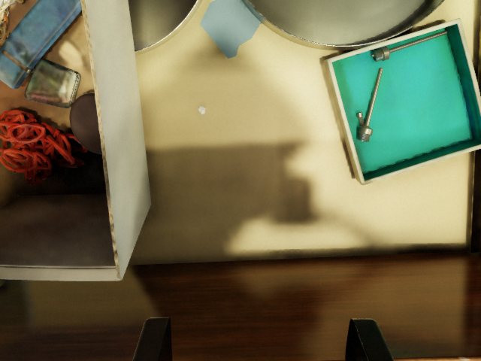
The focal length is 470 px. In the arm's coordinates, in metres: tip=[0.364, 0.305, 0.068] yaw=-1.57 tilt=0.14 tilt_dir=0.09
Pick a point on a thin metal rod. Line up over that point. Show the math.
Thin metal rod: at (383, 54)
Going straight down, the gripper lands at: (251, 210)
Gap right in the picture ~ 0.071 m
Gap up in the picture ~ 0.090 m
Picture right, in the arm's axes = (cos(yaw), sin(yaw)) = (cos(-1.57), sin(-1.57)) = (0.001, -1.000)
Picture up, in the arm's axes = (-sin(yaw), cos(yaw)) = (1.000, 0.001)
Move = gap right * picture right + gap up * picture up = 0.071 * (0.001, -1.000) + 0.090 * (1.000, 0.001) = (0.090, -0.071) m
Target = tip + move = (0.364, 0.305) + (0.090, -0.071) = (0.454, 0.234) m
Length of the move = sqrt(0.090**2 + (-0.071)**2) = 0.115 m
Lined up already (within 0.02 m)? 0.115 >= 0.02, so no
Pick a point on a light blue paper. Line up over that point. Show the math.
Light blue paper: at (228, 27)
Going straight down, the gripper lands at: (251, 210)
Gap right in the picture ~ -0.014 m
Gap up in the picture ~ 0.105 m
Picture right, in the arm's axes = (cos(yaw), sin(yaw)) = (cos(-1.57), sin(-1.57)) = (0.001, -1.000)
Picture up, in the arm's axes = (-sin(yaw), cos(yaw)) = (1.000, 0.001)
Move = gap right * picture right + gap up * picture up = -0.014 * (0.001, -1.000) + 0.105 * (1.000, 0.001) = (0.105, 0.014) m
Target = tip + move = (0.364, 0.305) + (0.105, 0.014) = (0.469, 0.319) m
Length of the move = sqrt(0.105**2 + 0.014**2) = 0.106 m
Lined up already (within 0.02 m)? 0.106 >= 0.02, so no
